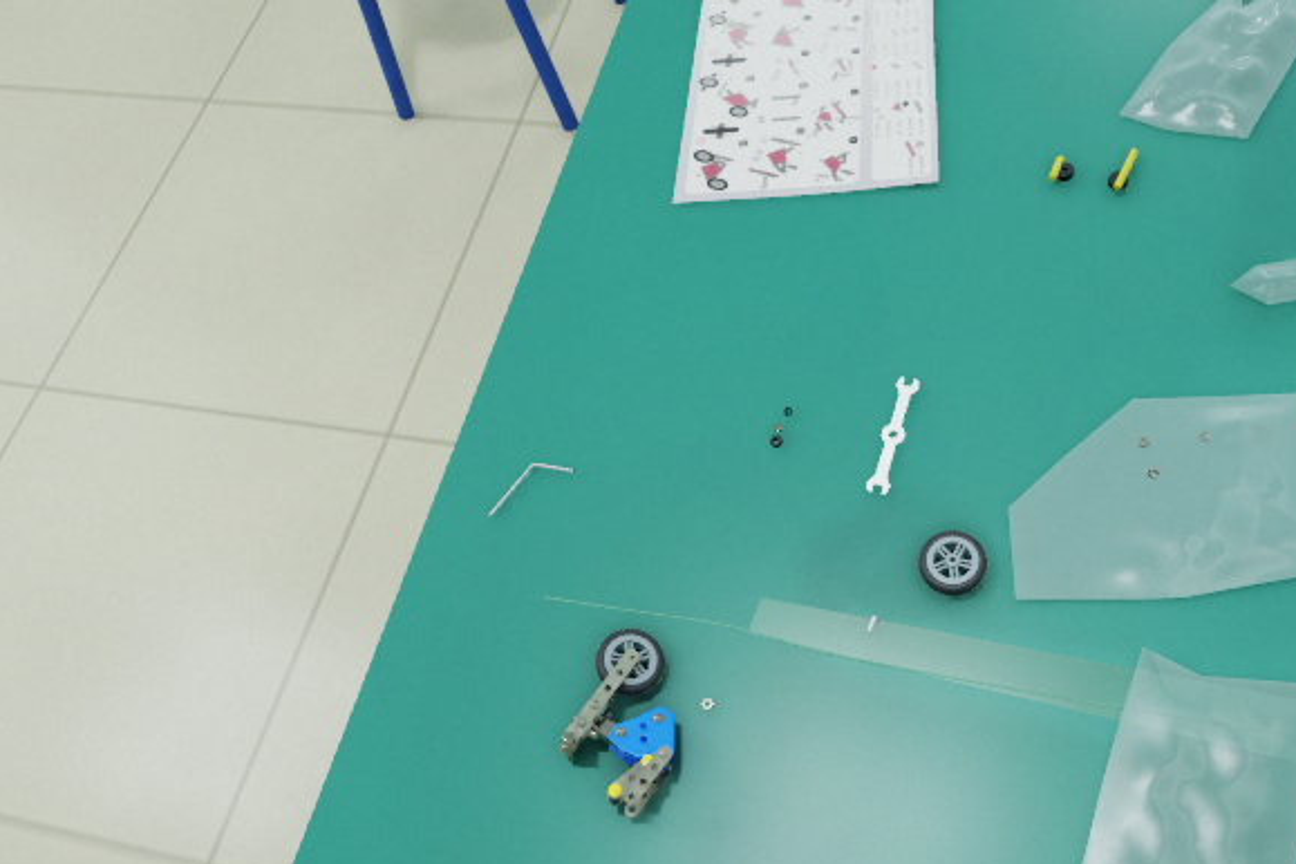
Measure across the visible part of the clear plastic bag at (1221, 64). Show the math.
Physical span ~ 7.5 cm
Endpoints: (1177, 38), (1273, 95)
Span in the image = sqrt((1273 - 1177)**2 + (95 - 38)**2) = 112 px
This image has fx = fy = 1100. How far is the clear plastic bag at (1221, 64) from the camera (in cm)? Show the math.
Distance from the camera = focal length * physical span / span in the image = 1100 * 7.5 / 112 = 73.7 cm
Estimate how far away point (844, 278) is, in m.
0.67
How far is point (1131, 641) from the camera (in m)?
0.55
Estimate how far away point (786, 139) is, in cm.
72.8
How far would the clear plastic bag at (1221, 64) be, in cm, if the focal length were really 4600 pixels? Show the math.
Distance from the camera = focal length * physical span / span in the image = 4600 * 7.5 / 112 = 308.0 cm
